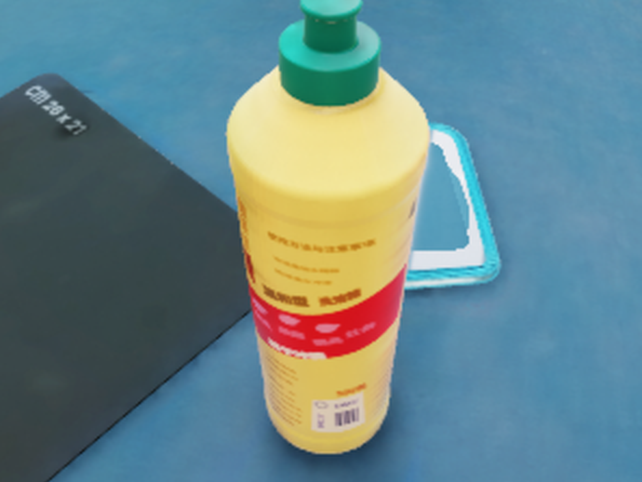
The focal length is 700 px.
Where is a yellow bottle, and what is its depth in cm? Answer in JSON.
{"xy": [338, 238], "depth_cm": 20.3}
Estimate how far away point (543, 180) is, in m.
0.472
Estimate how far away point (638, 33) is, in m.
0.618
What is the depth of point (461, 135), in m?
0.485
